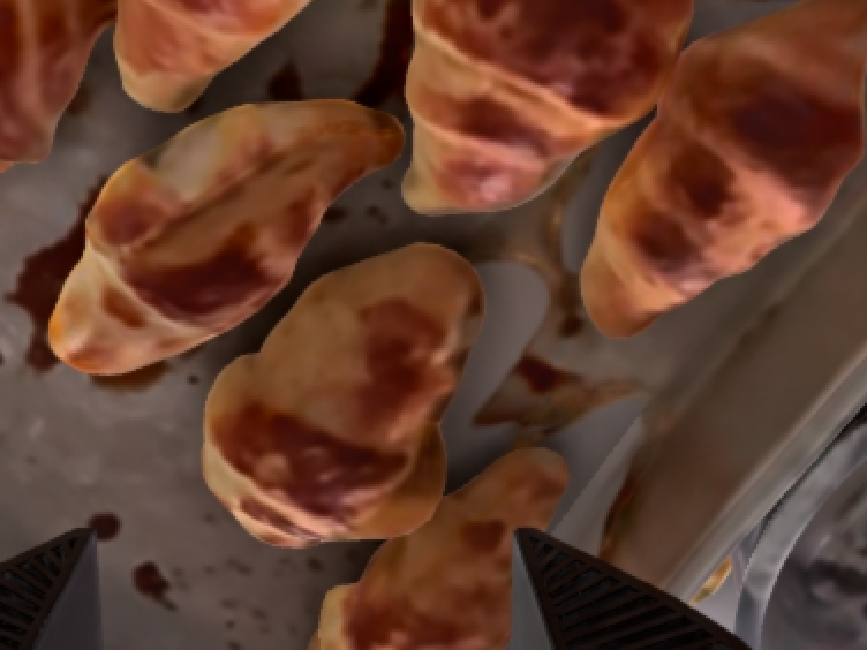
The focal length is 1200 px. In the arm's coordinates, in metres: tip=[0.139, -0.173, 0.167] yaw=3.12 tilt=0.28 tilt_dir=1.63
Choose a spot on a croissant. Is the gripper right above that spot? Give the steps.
Croissant: pixel (743, 176)
Where the gripper would land: (311, 303)
Gap right in the image ~ 0.091 m
Gap up in the image ~ 0.038 m
Image right, in the arm's axes = (cos(yaw), sin(yaw)) = (cos(3.12), sin(3.12)) = (-1.000, 0.022)
Image up, in the arm's axes = (-sin(yaw), cos(yaw)) = (-0.022, -1.000)
Move = gap right * image right + gap up * image up = 0.091 * (-1.000, 0.022) + 0.038 * (-0.022, -1.000) = (-0.092, -0.036) m
Target = tip + move = (0.139, -0.173) + (-0.092, -0.036) = (0.047, -0.209) m
Length of the move = sqrt((-0.092)**2 + (-0.036)**2) = 0.099 m
Lined up (within 0.02 m)? 0.099 >= 0.02, so no
